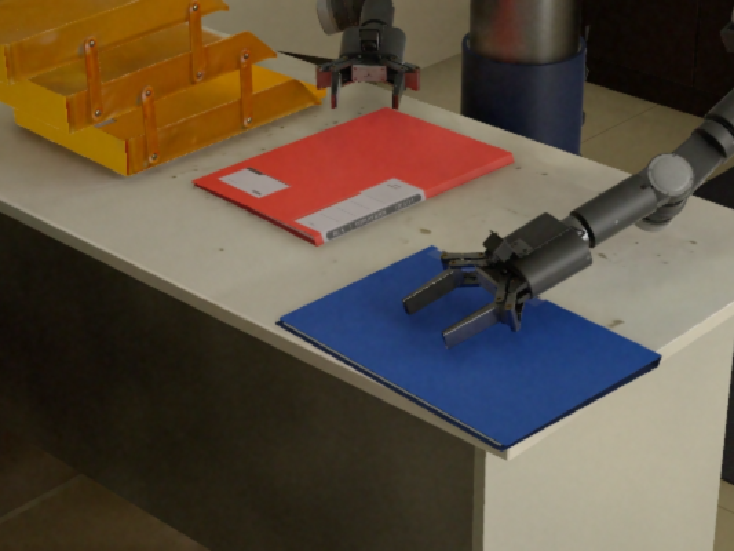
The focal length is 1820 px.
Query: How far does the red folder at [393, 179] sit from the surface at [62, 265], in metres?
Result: 0.46
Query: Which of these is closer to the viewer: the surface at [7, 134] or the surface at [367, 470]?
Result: surface at [367, 470]
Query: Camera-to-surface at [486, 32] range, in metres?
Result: 2.56
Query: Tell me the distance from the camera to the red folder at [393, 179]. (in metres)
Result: 2.33
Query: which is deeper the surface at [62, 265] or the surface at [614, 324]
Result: surface at [62, 265]
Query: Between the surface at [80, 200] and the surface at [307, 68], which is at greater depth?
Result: surface at [307, 68]
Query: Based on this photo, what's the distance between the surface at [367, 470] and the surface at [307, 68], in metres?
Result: 0.80
